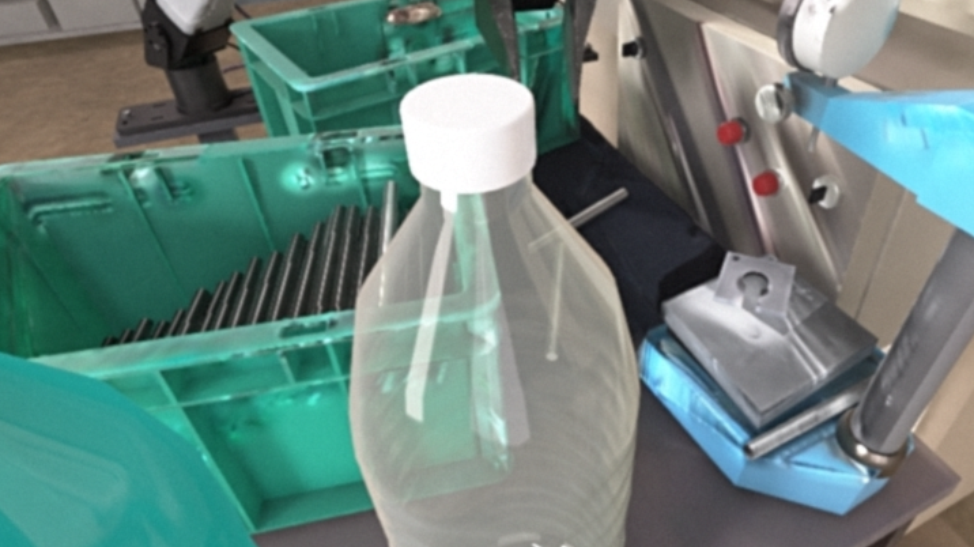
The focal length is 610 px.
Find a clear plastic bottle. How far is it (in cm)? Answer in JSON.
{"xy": [472, 347], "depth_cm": 14.5}
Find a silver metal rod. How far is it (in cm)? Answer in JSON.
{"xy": [761, 441], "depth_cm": 35.1}
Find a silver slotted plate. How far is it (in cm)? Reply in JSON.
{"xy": [735, 293], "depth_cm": 43.1}
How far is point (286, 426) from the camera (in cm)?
33.4
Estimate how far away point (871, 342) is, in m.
0.397
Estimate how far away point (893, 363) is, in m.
0.312
